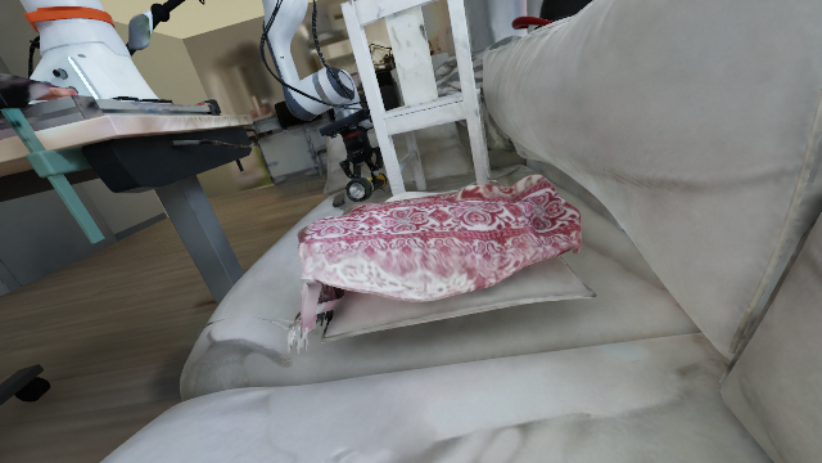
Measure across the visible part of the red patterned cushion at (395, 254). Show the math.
Actual size ≈ 34.2 cm
Edges: (302, 288), (561, 196)
Apparent size = √((561 - 302)² + (288 - 196)²) = 275 px
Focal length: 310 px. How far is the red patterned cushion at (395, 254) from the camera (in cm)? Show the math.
Distance from the camera = focal length · actual size / apparent size = 310 · 34.2 / 275 = 38.6 cm
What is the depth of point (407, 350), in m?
0.447
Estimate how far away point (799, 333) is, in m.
0.220
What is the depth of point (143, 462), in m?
0.310
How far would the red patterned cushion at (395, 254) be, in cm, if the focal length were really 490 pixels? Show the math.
Distance from the camera = focal length · actual size / apparent size = 490 · 34.2 / 275 = 60.9 cm
